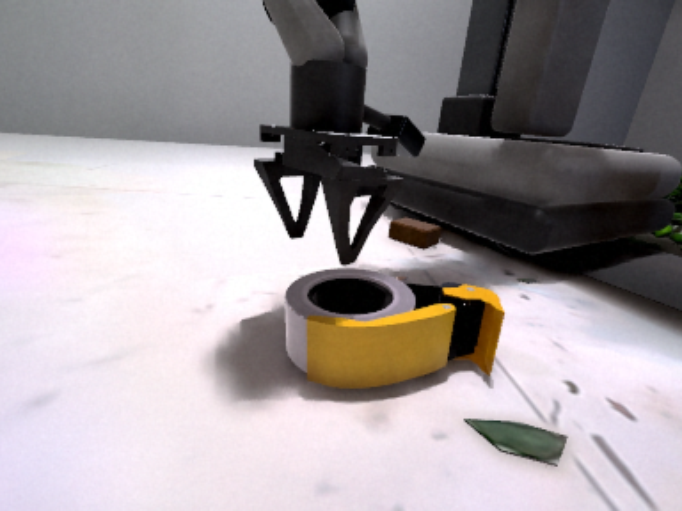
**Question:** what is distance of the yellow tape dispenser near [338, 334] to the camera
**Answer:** 23.2 cm.

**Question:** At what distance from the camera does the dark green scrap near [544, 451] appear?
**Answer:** 20.4 cm.

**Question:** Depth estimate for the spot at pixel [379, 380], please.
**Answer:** 24.8 cm.

